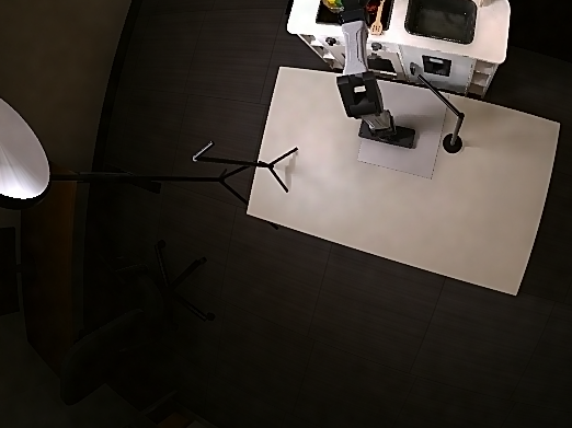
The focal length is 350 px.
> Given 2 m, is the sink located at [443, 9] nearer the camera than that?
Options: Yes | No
Yes
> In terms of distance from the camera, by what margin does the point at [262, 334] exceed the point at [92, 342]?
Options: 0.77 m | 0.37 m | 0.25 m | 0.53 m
0.77 m
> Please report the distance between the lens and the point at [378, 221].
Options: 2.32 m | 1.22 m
1.22 m
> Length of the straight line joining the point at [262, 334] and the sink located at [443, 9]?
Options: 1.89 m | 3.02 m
1.89 m
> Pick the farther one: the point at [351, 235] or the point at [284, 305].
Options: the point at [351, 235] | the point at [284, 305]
the point at [284, 305]
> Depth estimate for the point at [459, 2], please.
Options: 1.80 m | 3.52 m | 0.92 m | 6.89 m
0.92 m
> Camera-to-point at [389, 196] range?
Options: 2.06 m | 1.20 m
1.20 m
